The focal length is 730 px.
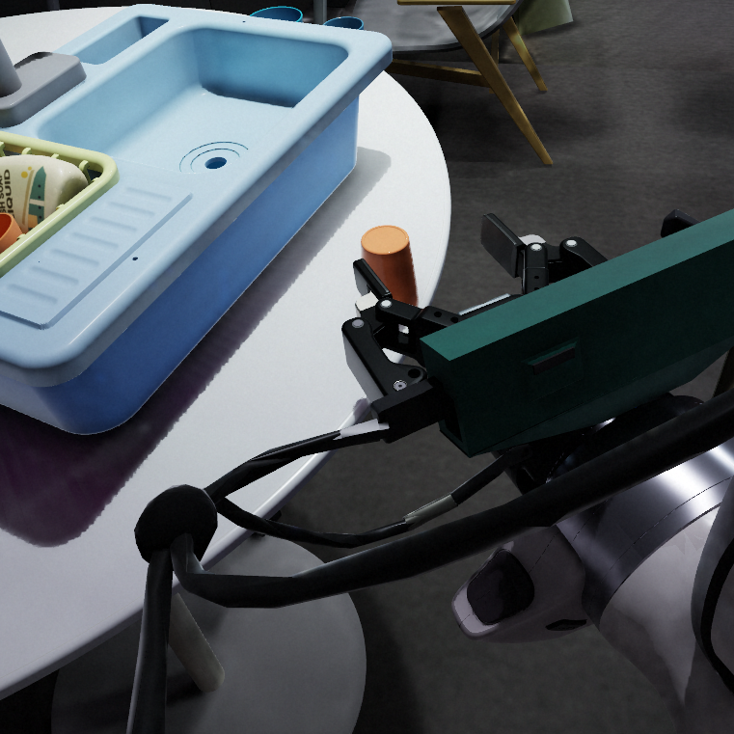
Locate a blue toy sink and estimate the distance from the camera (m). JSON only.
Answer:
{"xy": [266, 76], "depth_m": 0.623}

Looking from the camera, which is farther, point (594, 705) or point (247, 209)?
point (594, 705)

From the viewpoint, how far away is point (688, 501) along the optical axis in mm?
241

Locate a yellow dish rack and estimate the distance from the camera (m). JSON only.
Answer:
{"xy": [49, 150], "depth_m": 0.473}

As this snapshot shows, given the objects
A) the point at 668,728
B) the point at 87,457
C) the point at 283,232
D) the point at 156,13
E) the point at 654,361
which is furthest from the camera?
the point at 668,728

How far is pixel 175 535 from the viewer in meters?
0.168

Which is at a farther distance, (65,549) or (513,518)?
(65,549)

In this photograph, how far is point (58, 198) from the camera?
0.433 metres

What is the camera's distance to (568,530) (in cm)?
26.6

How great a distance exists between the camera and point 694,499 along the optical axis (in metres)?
0.240

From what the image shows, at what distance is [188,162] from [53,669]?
38.3 centimetres

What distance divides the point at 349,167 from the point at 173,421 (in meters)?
0.274

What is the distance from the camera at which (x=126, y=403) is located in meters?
0.432

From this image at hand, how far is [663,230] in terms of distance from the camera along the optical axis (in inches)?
25.71

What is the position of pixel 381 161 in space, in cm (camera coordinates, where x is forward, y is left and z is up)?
(62.5, -1.2, 17.6)

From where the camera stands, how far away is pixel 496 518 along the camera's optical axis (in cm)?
10.1

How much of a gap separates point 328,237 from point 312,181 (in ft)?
0.142

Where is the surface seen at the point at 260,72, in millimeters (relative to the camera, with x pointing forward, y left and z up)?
(623, 91, 251)
